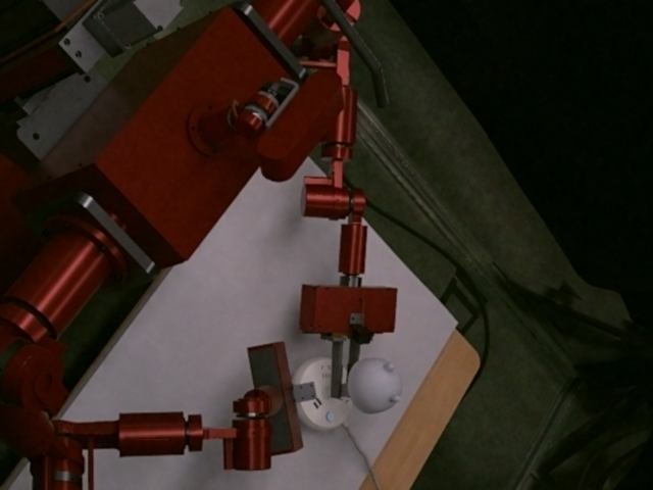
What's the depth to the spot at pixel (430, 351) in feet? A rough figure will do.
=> Approx. 9 feet.
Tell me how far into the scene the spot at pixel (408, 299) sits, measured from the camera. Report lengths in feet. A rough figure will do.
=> Approx. 9 feet.
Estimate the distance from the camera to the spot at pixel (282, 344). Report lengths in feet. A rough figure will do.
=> Approx. 8 feet.
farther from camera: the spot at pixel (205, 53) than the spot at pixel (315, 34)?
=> No.
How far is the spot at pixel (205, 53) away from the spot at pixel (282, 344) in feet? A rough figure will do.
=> Approx. 2 feet.
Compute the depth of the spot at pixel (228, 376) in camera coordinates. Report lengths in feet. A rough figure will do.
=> Approx. 8 feet.
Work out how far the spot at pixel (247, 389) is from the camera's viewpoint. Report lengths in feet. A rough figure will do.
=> Approx. 8 feet.
